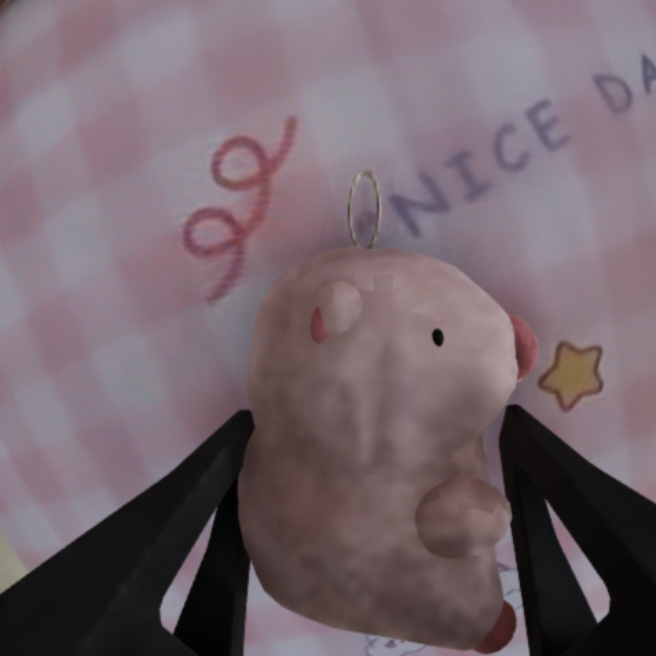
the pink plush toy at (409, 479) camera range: 3.1 inches
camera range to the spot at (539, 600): 3.0 inches
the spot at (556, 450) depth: 3.0 inches
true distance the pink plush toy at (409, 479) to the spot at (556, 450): 1.2 inches
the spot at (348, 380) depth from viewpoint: 3.0 inches
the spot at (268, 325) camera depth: 3.4 inches
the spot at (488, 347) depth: 3.2 inches
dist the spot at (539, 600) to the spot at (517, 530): 0.7 inches
